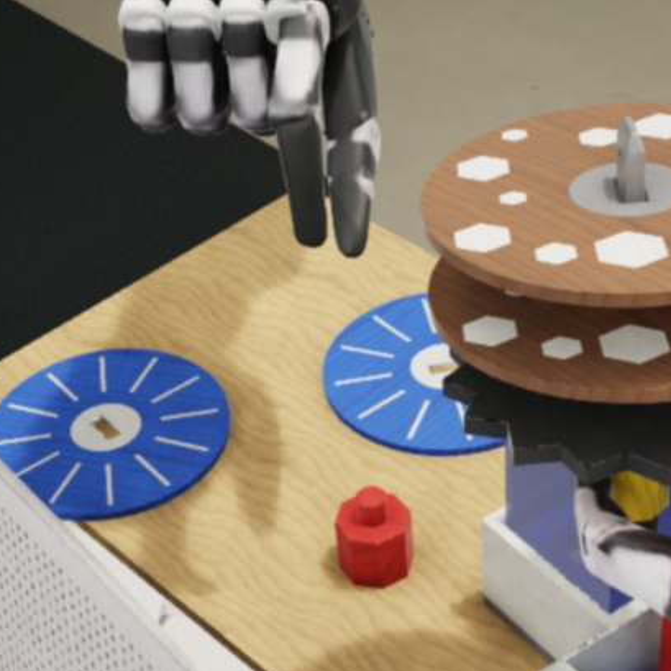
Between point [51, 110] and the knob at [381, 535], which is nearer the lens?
knob at [381, 535]

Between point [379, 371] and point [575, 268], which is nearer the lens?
point [575, 268]

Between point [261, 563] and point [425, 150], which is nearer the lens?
point [261, 563]

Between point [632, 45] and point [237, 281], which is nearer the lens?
point [237, 281]

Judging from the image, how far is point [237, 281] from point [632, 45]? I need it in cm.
177.0

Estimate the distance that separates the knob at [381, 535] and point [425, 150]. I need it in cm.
170.1

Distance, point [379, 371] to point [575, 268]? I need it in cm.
34.4

